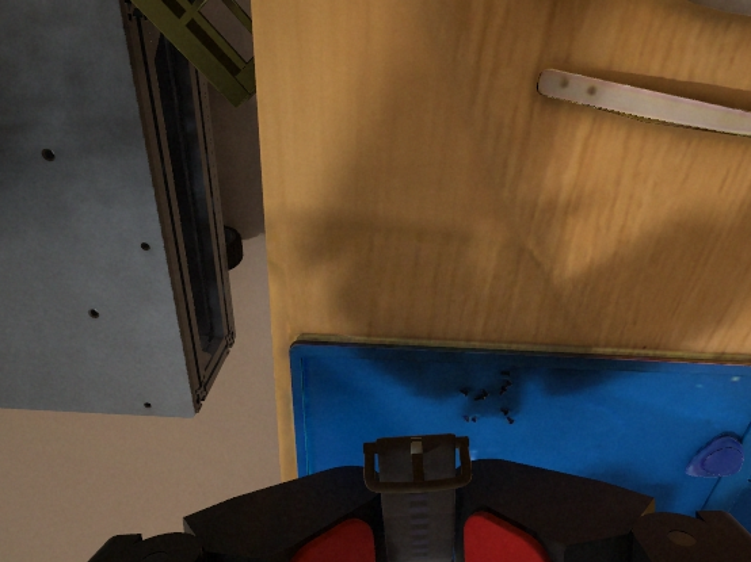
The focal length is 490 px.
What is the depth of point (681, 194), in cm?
15.3
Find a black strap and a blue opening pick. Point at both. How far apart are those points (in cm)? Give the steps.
Black strap: pixel (422, 484), depth ≈ 11.9 cm
Blue opening pick: pixel (713, 465), depth ≈ 20.9 cm
Offset in the image plane ≈ 12.9 cm
Depth offset = 20.9 - 11.9 = 9.0 cm
Total distance = sqrt(offset in the image plane^2 + depth offset^2) = sqrt(12.9^2 + 9.0^2) = 15.7 cm
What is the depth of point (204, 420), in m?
1.211
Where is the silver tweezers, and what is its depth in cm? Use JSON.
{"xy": [719, 117], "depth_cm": 13.6}
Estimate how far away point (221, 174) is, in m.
0.903
